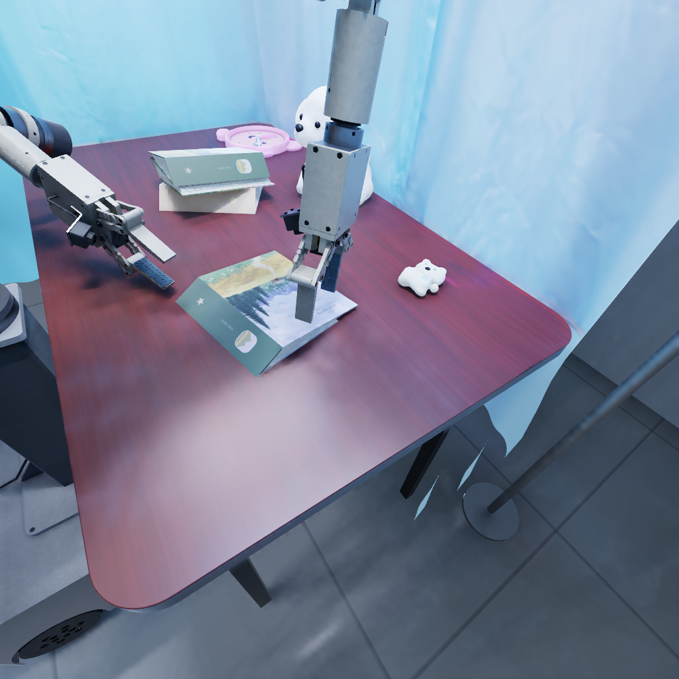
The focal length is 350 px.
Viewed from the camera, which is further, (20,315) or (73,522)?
(73,522)

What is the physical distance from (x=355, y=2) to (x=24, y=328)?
57.6 cm

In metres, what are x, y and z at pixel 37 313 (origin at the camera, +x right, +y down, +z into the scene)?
(-1.279, -0.108, 1.490)

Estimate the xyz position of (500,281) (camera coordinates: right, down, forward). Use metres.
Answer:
(0.267, -0.096, 0.581)

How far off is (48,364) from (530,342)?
2.411ft

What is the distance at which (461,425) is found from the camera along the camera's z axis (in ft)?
4.056

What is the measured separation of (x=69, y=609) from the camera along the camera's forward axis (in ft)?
2.243

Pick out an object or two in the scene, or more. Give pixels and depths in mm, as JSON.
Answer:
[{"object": "small white plush bear", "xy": [426, 274], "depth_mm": 543}, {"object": "green photo album", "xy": [178, 174], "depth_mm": 619}]

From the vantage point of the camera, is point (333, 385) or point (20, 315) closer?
point (333, 385)

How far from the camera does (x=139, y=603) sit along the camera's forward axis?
270 mm

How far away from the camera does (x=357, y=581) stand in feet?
2.975

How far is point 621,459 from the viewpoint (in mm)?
1180

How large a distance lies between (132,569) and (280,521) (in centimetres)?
12.0

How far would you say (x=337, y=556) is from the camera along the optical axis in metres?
0.942

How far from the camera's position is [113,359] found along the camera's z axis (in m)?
0.428

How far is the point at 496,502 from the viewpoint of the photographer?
0.981 m

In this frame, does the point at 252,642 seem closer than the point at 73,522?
No

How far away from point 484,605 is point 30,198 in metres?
1.364
